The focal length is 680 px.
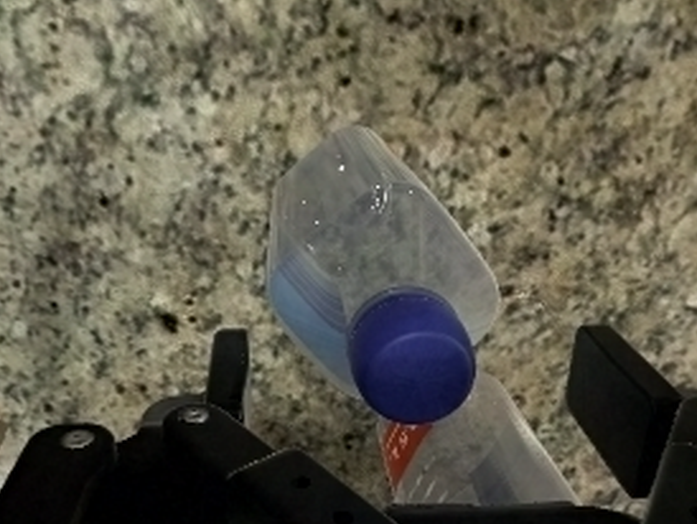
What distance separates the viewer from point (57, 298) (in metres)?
0.34

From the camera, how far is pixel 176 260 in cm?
33.5

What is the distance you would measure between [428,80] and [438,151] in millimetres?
32

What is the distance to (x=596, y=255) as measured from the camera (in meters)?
0.36

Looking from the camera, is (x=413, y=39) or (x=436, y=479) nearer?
(x=436, y=479)

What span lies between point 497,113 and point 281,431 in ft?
0.65

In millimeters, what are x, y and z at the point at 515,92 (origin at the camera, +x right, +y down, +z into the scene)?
(74, -74, 328)

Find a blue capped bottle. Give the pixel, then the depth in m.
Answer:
(344, 189), 0.221 m

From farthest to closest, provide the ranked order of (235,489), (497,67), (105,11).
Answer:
(497,67) > (105,11) > (235,489)

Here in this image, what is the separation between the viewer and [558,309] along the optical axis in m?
0.36

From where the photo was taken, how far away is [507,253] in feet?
1.16

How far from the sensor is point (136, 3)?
29.9 centimetres

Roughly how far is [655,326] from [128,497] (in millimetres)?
334

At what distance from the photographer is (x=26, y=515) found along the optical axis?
0.09 m

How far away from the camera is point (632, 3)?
1.056 ft

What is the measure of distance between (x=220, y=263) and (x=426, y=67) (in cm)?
13.1

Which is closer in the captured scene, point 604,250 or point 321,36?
point 321,36

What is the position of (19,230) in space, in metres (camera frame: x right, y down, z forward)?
(-0.160, -0.015, 0.322)
